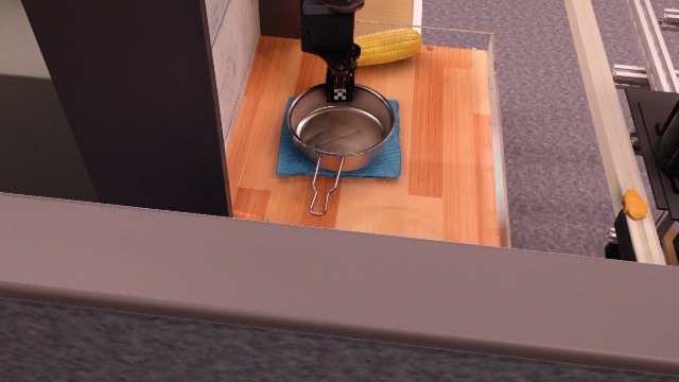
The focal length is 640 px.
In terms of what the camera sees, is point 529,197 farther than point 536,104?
No

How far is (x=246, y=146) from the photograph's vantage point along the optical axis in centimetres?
60.6

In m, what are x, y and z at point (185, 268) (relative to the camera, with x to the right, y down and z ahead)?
(-0.057, 0.029, 0.239)

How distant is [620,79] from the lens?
2.380 feet

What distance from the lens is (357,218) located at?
1.826ft

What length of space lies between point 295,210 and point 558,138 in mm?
990

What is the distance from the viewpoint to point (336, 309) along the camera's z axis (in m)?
0.231

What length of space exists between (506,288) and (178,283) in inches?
4.75

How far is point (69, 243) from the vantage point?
0.244m

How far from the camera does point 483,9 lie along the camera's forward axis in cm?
170.1

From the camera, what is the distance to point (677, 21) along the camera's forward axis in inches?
31.59

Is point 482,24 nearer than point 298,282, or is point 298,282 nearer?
point 298,282

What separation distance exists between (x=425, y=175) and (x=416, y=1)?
47.4cm

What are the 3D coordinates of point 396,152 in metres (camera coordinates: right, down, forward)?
(0.053, -0.036, 0.600)

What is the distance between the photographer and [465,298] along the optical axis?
23.6cm

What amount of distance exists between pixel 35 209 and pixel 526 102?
1348 millimetres

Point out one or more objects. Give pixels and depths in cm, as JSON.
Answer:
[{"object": "yellow corn", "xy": [380, 44], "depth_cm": 66.7}, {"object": "silver metal pot", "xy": [353, 126], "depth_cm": 61.9}]

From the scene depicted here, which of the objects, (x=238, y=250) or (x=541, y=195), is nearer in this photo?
(x=238, y=250)
